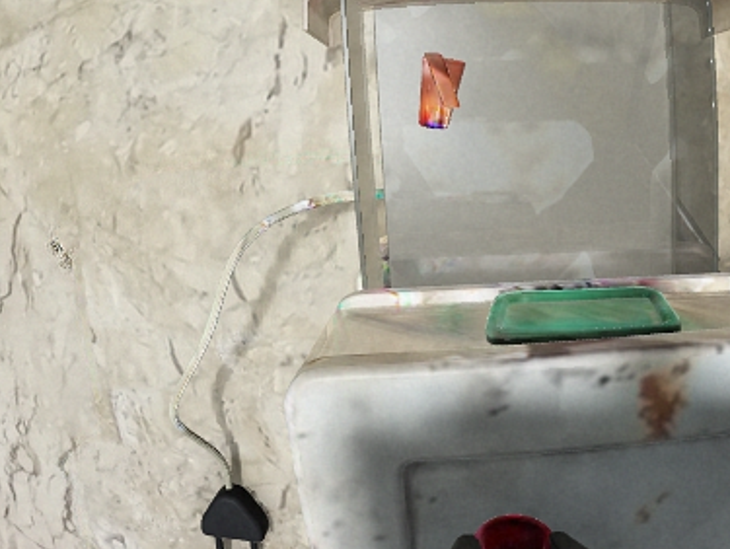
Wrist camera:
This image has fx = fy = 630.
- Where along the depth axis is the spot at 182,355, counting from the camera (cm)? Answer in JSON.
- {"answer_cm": 29.0}
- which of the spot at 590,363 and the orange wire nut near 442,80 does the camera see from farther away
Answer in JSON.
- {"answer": "orange wire nut near 442,80"}
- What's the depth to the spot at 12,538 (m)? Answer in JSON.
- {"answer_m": 0.339}
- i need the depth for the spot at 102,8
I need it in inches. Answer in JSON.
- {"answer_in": 10.2}
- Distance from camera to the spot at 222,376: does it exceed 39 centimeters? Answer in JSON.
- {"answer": false}
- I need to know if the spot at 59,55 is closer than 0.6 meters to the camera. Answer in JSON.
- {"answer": true}
